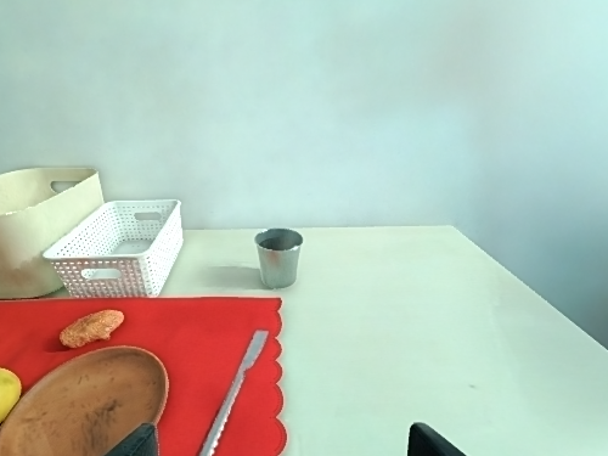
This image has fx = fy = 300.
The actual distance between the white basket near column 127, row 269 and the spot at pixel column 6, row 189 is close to 358 mm.
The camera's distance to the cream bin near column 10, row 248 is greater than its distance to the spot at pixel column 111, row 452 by 288 mm.
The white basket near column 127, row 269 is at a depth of 393 mm.
